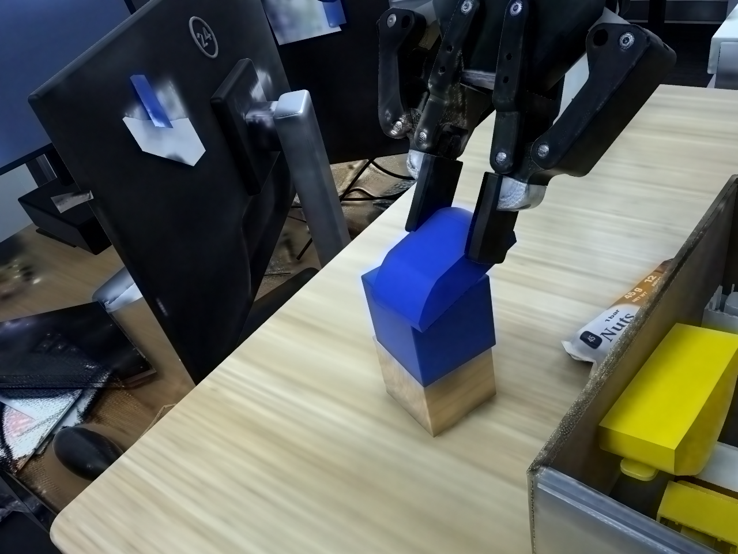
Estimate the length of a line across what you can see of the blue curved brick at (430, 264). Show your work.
Physical size ≈ 3.8 cm
Opposite edges: (404, 237), (461, 296)
Size in pixels = √((461 − 404)² + (296 − 237)²) = 82 px
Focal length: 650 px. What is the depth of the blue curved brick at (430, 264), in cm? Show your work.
Depth = focal length × physical size ÷ size in pixels = 650 × 3.8 ÷ 82 = 30.1 cm
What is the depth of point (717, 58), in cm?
89.2
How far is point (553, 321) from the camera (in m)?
0.45
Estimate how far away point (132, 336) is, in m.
1.04
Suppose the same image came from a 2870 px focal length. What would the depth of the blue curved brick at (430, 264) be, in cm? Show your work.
Depth = focal length × physical size ÷ size in pixels = 2870 × 3.8 ÷ 82 = 133.0 cm
